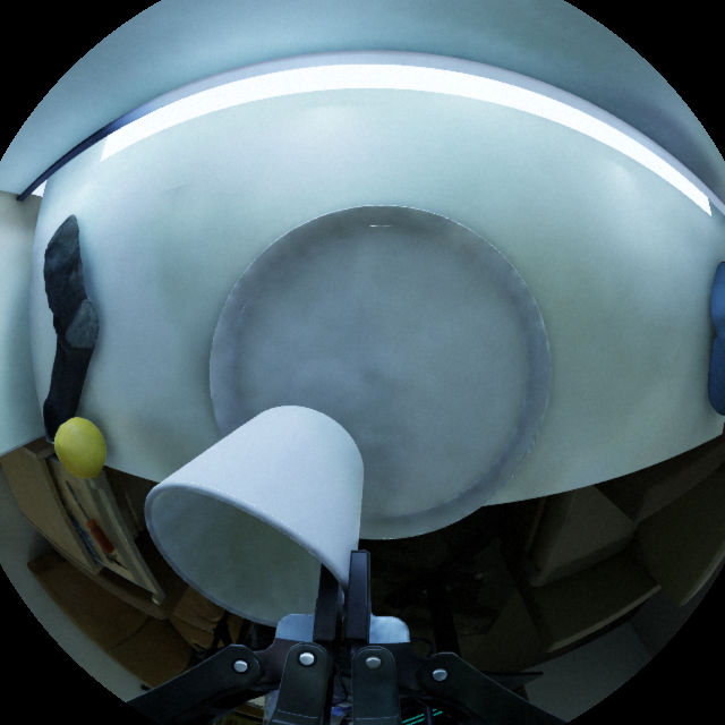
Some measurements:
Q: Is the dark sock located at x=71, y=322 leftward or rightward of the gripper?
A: left
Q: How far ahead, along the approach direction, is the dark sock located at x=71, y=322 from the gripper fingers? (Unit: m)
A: approx. 0.129 meters
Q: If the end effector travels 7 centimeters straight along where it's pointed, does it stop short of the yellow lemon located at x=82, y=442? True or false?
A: true
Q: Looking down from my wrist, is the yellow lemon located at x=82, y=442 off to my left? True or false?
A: true
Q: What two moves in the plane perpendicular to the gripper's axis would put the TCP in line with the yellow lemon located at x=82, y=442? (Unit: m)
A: left: 0.293 meters, then down: 0.040 meters
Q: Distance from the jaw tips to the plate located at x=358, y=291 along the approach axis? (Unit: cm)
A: approx. 14.2 centimeters
